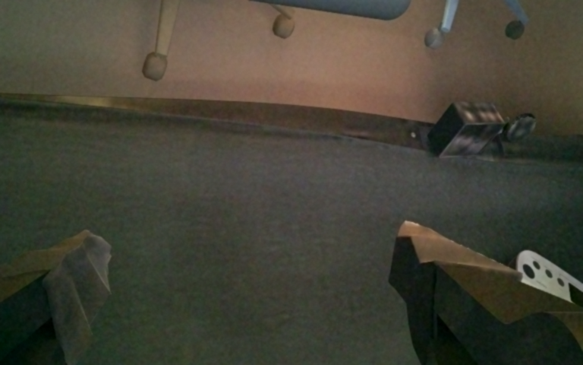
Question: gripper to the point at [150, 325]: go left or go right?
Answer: left

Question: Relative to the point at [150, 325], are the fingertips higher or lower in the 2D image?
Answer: higher

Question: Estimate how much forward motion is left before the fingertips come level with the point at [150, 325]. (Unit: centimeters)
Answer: 20.6

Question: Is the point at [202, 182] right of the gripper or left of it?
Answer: left

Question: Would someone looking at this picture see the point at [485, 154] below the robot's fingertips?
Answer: no

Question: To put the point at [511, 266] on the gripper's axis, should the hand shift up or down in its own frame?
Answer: down

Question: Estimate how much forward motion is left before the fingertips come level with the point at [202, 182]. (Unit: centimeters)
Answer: 28.3

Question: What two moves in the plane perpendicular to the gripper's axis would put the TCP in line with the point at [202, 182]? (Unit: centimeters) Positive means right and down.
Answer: [-5.4, +8.4]

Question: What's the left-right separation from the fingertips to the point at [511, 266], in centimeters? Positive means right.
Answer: +19.5

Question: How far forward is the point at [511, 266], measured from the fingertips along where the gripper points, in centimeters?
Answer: 33.9

